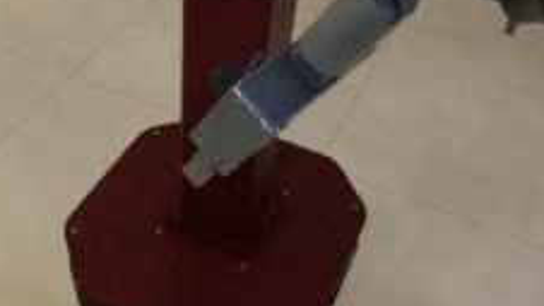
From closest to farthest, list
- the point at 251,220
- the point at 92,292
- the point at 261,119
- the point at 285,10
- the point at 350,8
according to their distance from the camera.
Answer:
1. the point at 350,8
2. the point at 261,119
3. the point at 285,10
4. the point at 92,292
5. the point at 251,220

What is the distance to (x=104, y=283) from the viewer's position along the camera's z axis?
1277 millimetres

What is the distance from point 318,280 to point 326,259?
0.05m

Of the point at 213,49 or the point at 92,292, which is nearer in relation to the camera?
the point at 213,49

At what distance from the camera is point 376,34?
1.612 feet

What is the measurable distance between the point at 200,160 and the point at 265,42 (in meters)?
0.44

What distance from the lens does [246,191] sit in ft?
4.15

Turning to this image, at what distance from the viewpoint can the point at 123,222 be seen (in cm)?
138.0

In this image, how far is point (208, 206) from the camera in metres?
1.32

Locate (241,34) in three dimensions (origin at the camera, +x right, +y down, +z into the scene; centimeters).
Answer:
(-4.4, -16.8, 105.2)

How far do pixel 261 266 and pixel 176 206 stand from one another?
8.14 inches

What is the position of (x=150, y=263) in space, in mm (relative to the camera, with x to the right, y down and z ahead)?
(-221, 202, 1317)

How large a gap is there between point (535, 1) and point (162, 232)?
88.9 cm

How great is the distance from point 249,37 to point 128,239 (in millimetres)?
503

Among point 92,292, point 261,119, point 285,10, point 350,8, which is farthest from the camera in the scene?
point 92,292

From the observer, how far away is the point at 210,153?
574 millimetres

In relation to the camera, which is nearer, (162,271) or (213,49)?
(213,49)

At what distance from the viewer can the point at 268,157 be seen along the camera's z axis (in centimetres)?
131.2

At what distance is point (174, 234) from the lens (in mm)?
1372

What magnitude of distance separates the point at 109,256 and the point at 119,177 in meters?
0.20

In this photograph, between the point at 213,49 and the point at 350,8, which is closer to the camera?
the point at 350,8

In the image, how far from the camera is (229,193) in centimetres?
127.9

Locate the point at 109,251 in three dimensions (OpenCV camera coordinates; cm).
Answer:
(-29.8, 18.2, 132.7)
